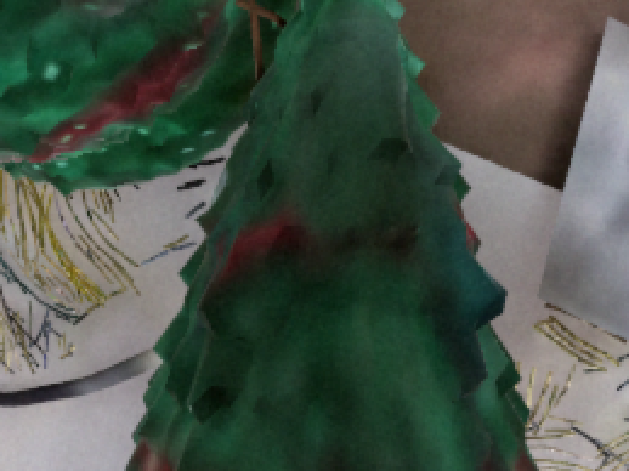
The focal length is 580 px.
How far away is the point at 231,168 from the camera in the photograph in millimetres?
67

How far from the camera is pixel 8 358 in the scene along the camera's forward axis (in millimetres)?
159

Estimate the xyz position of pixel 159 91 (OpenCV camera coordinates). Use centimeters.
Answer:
(-2.4, -2.2, 8.5)

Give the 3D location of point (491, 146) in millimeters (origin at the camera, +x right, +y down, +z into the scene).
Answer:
(36, -18, 114)

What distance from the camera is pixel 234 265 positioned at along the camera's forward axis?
0.06m

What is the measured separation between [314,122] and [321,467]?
1.37 inches

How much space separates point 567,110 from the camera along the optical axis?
10.8 centimetres

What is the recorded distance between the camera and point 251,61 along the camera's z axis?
102 mm

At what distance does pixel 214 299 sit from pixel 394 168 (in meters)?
0.02

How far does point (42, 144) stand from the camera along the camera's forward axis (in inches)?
3.32

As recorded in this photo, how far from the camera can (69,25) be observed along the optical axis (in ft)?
0.20

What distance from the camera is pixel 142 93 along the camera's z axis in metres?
0.08

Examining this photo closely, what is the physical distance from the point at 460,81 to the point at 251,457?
8.7 cm

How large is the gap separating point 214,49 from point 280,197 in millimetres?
39

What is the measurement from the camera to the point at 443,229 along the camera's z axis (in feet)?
0.20

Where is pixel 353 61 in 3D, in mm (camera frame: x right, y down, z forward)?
(4, -19, 61)
